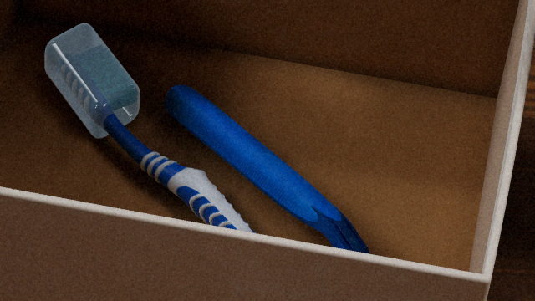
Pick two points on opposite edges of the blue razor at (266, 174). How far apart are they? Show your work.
True size ≈ 1.2 cm
Edge pixels: (256, 187), (280, 158)
Size in pixels = √((280 - 256)² + (187 - 158)²) = 38 px
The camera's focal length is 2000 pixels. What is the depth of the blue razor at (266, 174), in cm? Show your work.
Distance = focal length · true size / size in pixels = 2000 · 1.2 / 38 = 63.2 cm
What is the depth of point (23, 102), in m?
0.690
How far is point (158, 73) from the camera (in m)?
0.705
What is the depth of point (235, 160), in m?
0.657
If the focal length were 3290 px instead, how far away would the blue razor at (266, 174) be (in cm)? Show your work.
Distance = focal length · true size / size in pixels = 3290 · 1.2 / 38 = 103.9 cm
